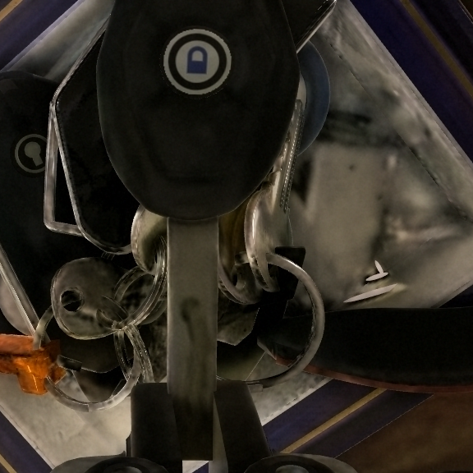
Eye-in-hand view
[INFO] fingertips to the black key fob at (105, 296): 4.1 cm
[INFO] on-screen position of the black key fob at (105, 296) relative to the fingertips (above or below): above
